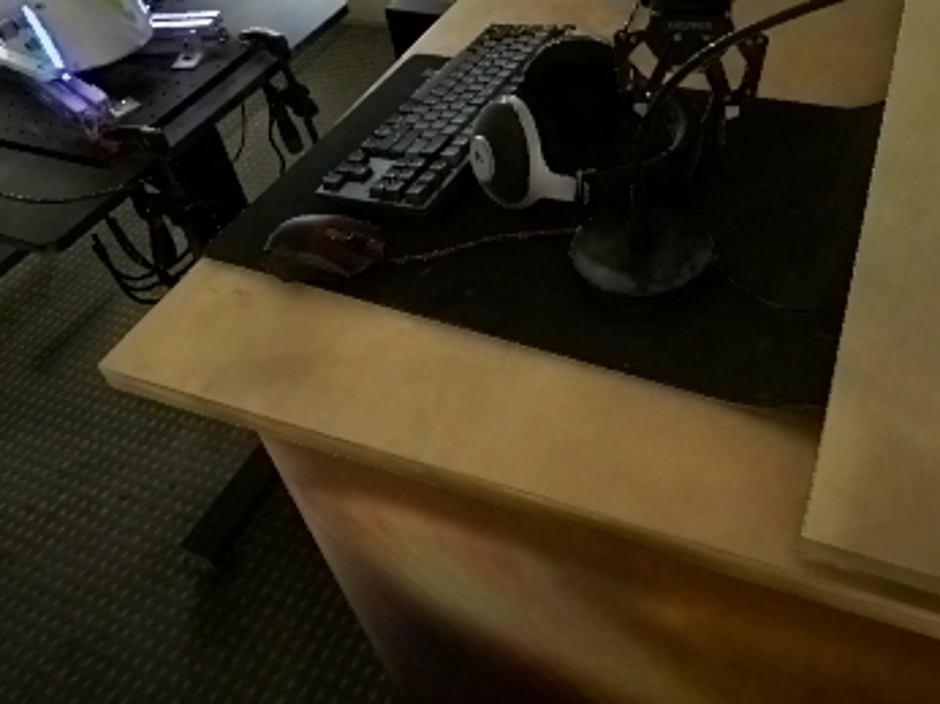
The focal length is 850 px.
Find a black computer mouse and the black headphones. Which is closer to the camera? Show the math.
Black computer mouse: pixel (357, 243), depth ≈ 74.9 cm
Black headphones: pixel (582, 91), depth ≈ 85.7 cm
Depths: 74.9 < 85.7
Closer to the camera: black computer mouse
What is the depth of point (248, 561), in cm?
141.8
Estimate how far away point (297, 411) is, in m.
0.649
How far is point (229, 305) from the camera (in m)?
0.752
